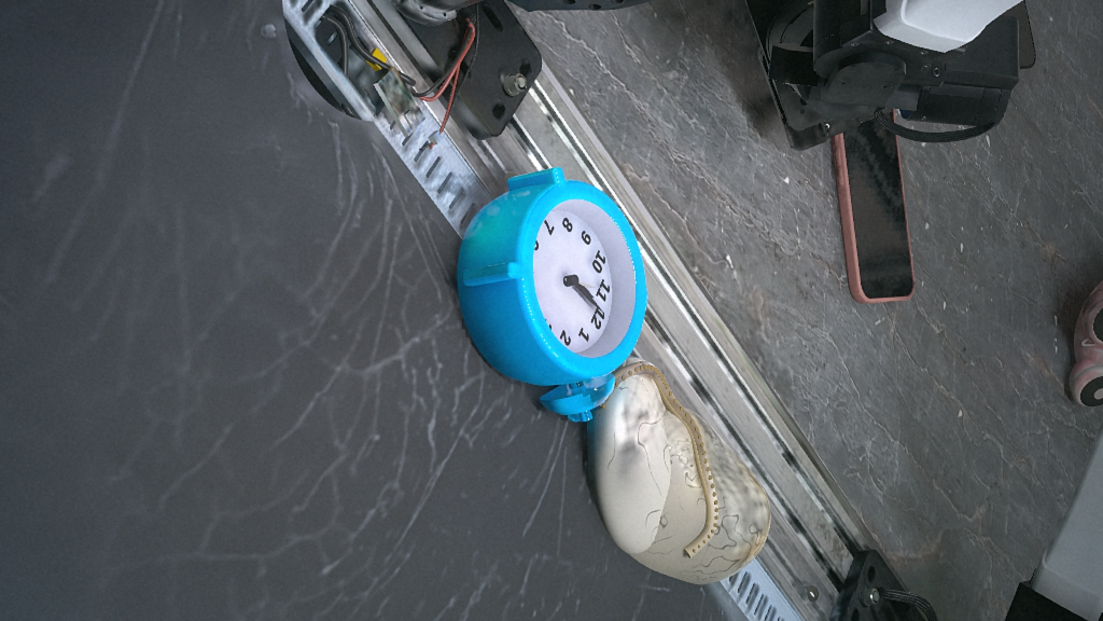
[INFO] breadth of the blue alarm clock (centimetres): 11
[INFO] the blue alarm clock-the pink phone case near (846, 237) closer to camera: blue alarm clock
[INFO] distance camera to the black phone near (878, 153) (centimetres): 130
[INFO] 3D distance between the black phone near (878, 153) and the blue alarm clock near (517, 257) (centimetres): 44
